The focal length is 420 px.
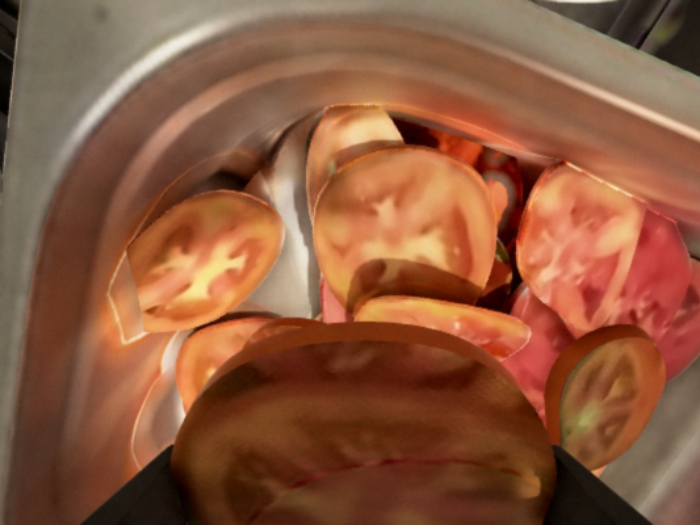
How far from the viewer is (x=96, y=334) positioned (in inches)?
5.40

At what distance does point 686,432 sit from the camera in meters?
0.220

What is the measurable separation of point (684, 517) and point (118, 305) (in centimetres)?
29.2

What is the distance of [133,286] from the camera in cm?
14.8

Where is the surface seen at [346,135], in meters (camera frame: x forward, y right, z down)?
(0.160, -0.001, -0.048)

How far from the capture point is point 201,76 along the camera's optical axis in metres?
0.099

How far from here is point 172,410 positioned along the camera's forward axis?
0.215m

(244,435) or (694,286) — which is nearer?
(244,435)

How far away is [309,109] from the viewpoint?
6.33 inches

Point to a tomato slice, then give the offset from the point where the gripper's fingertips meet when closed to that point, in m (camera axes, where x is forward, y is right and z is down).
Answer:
(179, 278), offset (0.069, -0.068, -0.038)

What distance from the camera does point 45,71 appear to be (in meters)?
0.088

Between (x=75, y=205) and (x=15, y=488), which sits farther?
(x=15, y=488)

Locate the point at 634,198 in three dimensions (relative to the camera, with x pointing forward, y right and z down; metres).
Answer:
(0.153, 0.106, -0.024)

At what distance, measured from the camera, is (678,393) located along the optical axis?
21.7 centimetres

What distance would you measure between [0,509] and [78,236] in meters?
0.088

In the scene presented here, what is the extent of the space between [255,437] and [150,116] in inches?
3.09

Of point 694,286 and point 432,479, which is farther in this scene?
point 694,286

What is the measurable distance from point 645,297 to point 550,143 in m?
0.099
